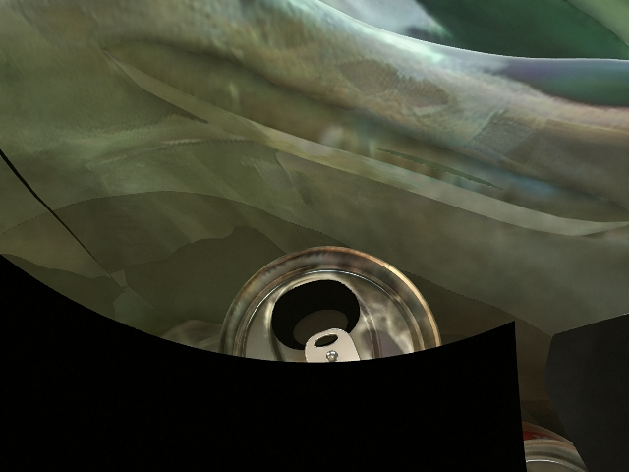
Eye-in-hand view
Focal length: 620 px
### For this image, determine the depth of the point at 614,66.
Options: 4.8 inches | 3.4 inches | 2.4 inches
4.8 inches

### Please tell me the depth of the point at 185,88 as seen from the camera.
Options: 5.7 inches | 8.3 inches
5.7 inches

### Tell me whether the point at 422,343 is closer to the camera than the point at 550,64.
Options: No | Yes
No

### How far is the point at 614,66 away from the point at 379,136?
Options: 6.9 inches | 1.9 inches | 3.7 inches
1.9 inches

### Depth estimate for the point at 379,136, please.
Options: 2.9 inches | 10.7 inches | 5.5 inches
5.5 inches

### Can you tell how far the point at 3,198 is from the camera?
Options: 3.8 inches | 7.2 inches
7.2 inches

### Depth estimate for the point at 411,127, please.
Options: 0.9 inches | 3.0 inches | 1.7 inches | 5.5 inches
5.5 inches

### Determine the distance from the point at 3,198 to the point at 422,343.
Options: 5.0 inches | 3.5 inches
5.0 inches

